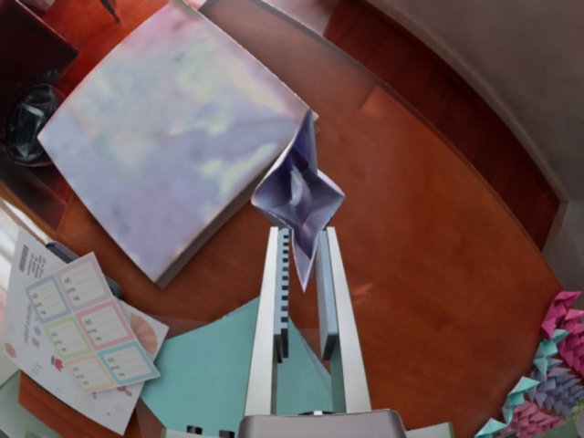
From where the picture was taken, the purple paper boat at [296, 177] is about 123 millimeters away.
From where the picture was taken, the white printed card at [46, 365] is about 169 millimeters away.
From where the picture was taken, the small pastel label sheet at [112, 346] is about 176 millimeters away.
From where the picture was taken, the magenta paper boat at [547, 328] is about 249 millimeters away.
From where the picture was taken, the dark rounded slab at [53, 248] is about 167 millimeters away.
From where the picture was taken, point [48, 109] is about 683 millimeters away.
